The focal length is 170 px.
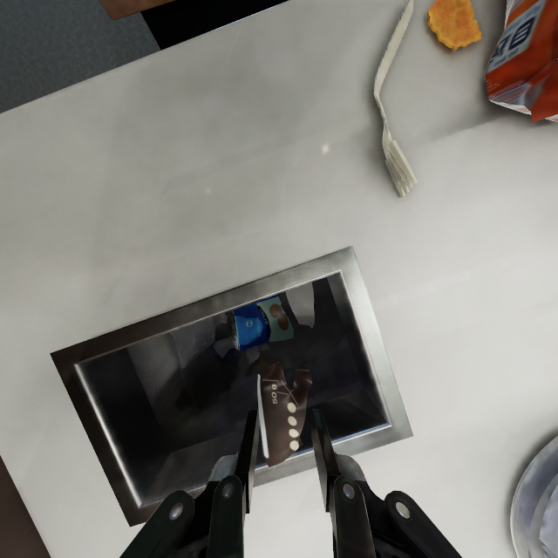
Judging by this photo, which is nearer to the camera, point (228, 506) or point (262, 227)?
point (228, 506)

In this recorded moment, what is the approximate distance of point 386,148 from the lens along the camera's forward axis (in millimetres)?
131

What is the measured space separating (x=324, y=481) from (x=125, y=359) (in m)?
0.232

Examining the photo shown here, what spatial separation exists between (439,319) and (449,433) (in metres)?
0.111

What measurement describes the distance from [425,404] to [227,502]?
0.183 metres

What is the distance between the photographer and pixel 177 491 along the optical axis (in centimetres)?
7.0

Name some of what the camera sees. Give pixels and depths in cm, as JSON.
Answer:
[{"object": "brown candy wrapper", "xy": [289, 405], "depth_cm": 11.5}, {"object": "white plastic fork", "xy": [404, 179], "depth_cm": 12.8}, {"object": "orange chip", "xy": [458, 28], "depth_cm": 13.1}]

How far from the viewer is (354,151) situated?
0.141 m

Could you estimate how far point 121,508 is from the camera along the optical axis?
0.537 feet

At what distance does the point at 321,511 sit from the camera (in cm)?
16.4

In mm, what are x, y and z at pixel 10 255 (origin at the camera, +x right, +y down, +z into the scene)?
(-238, -20, 148)

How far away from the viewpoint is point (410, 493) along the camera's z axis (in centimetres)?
16.3

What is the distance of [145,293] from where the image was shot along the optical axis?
0.150m

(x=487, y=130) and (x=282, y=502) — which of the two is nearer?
(x=487, y=130)

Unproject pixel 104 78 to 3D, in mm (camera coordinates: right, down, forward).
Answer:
(-144, -165, 138)

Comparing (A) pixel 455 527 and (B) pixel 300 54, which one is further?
(A) pixel 455 527

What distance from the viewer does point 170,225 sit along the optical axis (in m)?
0.146

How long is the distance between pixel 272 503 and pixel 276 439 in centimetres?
11.4
